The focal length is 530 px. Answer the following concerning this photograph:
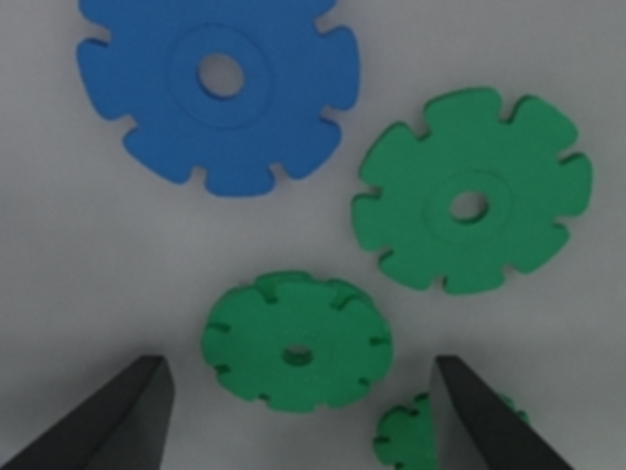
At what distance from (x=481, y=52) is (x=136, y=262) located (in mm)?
59

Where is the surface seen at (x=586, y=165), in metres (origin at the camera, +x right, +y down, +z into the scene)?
(0.036, -0.009, 0.071)

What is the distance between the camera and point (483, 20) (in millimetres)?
63

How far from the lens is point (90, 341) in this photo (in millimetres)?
97

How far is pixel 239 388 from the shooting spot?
0.320ft

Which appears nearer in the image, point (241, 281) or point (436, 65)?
point (436, 65)

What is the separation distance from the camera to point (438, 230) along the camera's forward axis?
78 mm

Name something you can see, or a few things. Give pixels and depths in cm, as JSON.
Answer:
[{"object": "green notched disc", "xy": [531, 184], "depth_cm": 7.3}]

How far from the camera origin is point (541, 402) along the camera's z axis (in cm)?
10.4

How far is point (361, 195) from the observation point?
0.248ft

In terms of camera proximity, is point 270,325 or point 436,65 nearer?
point 436,65

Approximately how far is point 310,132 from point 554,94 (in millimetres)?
31

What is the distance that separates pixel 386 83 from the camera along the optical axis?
6.8 cm

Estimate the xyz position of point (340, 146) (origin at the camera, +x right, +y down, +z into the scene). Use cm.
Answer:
(0.4, -1.2, 7.3)

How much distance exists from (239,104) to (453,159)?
0.093 ft

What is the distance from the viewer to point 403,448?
11.0 cm

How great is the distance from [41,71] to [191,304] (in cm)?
4.1
